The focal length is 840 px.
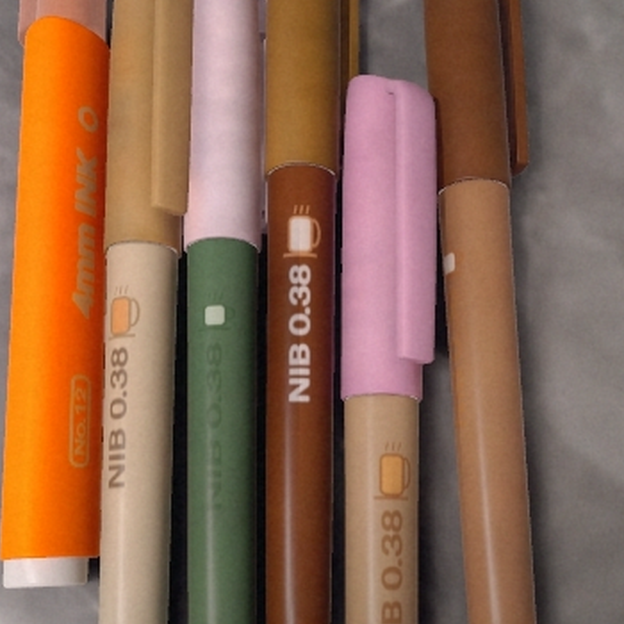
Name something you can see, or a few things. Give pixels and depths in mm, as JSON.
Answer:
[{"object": "pink pen cap", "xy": [407, 198], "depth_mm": 135}, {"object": "cream pen", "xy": [129, 293], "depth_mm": 140}]

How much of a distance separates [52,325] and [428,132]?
0.069m

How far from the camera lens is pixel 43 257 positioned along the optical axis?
139 mm

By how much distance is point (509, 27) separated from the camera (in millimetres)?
153

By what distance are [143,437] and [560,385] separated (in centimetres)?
7.0

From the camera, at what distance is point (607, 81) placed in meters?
0.157

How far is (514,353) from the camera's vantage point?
0.134 meters

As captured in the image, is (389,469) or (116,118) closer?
(389,469)

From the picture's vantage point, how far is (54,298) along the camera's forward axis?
138 mm

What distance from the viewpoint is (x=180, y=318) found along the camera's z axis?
0.495 feet

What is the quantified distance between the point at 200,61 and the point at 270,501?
0.077 metres

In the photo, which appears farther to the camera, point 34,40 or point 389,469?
point 34,40

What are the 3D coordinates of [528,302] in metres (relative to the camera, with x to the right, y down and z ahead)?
(0.038, -0.002, 0.146)

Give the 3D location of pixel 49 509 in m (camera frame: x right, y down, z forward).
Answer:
(-0.040, 0.030, 0.128)

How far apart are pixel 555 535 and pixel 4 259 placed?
11.0 cm

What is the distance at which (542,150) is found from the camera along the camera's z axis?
0.505ft

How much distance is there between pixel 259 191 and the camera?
0.148 meters
